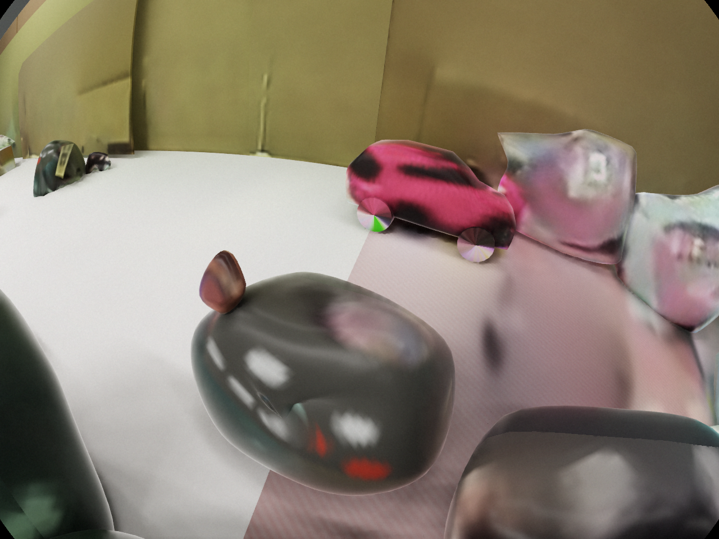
From the lens, the filled plastic bag @ [548, 191] is about 40.6 cm away.
From the viewpoint of this photo, the red toy car @ [435, 187] is 36.4 cm away.
From the lens, the spot at pixel [507, 176] is about 45.5 cm away.
